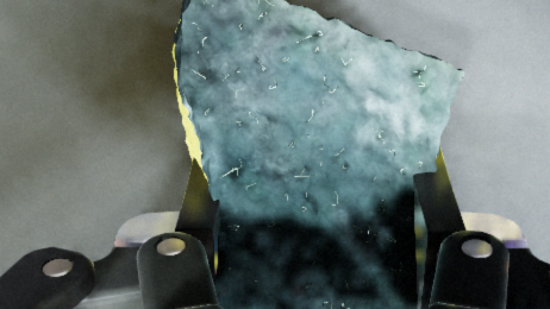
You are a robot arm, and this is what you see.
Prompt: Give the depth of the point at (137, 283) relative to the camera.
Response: approx. 5.9 in

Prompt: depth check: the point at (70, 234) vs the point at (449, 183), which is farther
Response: the point at (70, 234)

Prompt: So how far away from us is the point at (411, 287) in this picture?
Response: approx. 6.8 in

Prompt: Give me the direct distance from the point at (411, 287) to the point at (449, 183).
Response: approx. 0.9 in

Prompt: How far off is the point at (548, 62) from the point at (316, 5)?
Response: approx. 2.6 in

